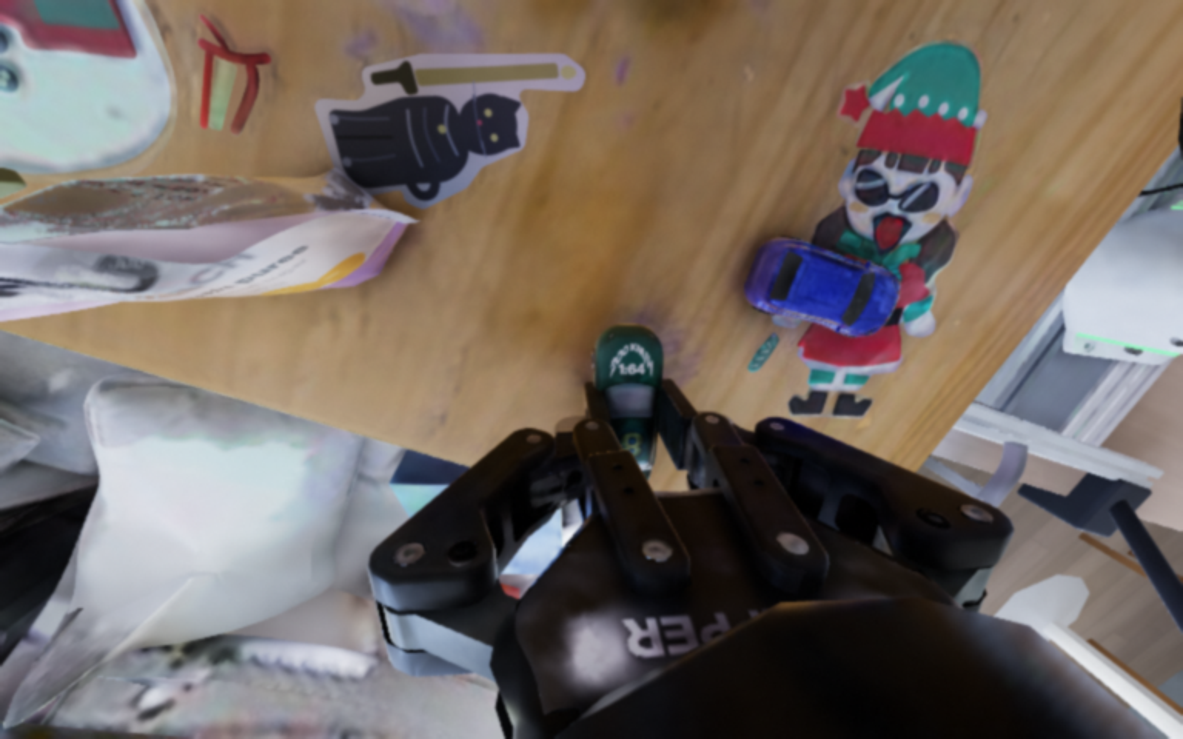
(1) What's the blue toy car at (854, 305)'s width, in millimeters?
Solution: roughly 30 millimeters
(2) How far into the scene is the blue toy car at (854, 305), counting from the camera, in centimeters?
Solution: It's about 17.1 centimeters away.
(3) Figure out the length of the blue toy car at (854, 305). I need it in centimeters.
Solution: Somewhere around 6.8 centimeters.
